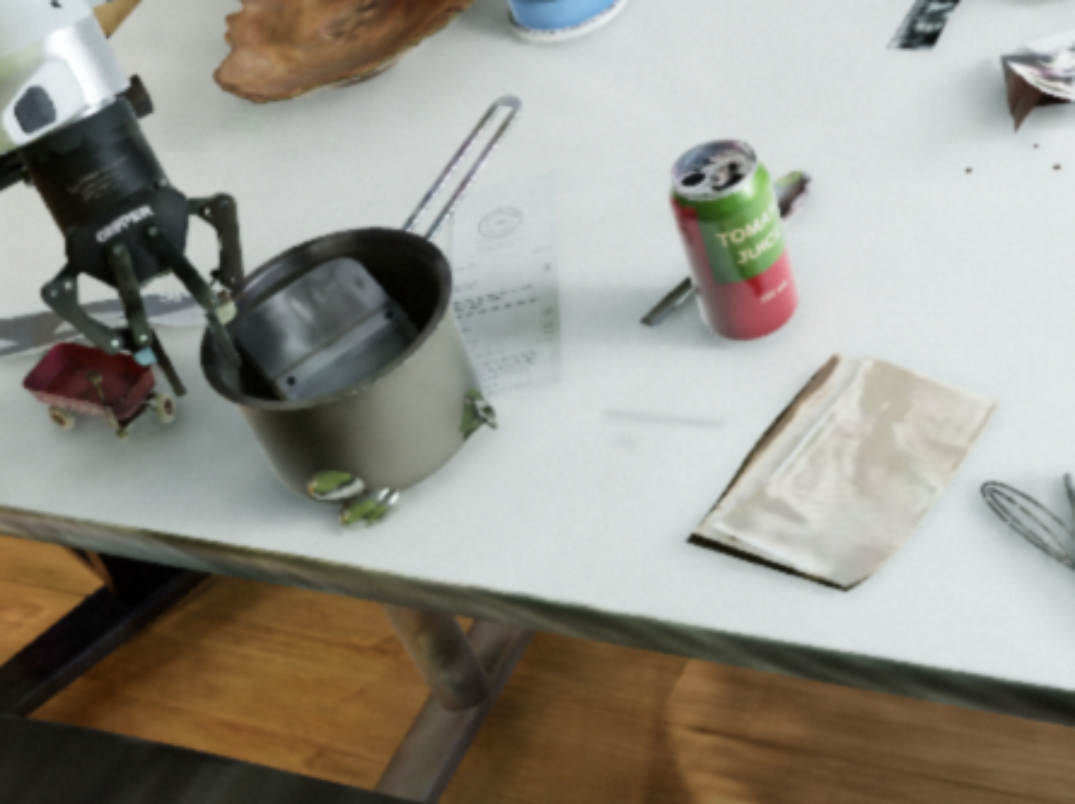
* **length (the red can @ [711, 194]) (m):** 0.13
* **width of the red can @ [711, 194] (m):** 0.06
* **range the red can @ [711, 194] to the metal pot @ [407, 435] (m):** 0.24
